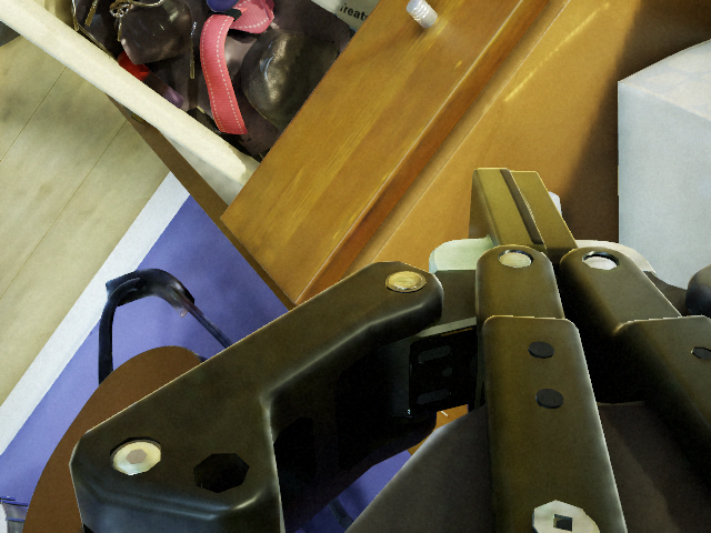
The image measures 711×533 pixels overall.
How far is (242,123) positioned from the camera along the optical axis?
2.128 ft

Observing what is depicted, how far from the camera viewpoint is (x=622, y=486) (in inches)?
3.41

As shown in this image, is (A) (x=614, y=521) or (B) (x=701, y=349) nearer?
(A) (x=614, y=521)

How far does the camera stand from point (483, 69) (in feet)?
1.434

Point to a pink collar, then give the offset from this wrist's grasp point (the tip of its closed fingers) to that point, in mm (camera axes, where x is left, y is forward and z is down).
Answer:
(216, 76), offset (137, 451, -135)

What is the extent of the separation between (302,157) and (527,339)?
417 millimetres

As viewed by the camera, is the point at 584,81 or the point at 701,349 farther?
the point at 584,81

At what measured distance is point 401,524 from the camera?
8.2cm

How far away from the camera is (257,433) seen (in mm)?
91

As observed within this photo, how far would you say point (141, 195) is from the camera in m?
1.546

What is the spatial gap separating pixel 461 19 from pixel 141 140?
114.0 cm

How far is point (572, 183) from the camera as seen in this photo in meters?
0.490

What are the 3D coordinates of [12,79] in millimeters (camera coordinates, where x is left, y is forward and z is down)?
(568, 1350, -310)

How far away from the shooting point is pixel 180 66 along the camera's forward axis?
636 mm

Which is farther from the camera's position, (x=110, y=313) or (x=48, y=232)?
(x=48, y=232)

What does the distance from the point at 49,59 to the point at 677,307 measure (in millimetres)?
1406

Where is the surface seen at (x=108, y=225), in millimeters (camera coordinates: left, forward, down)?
(467, 1540, -77)
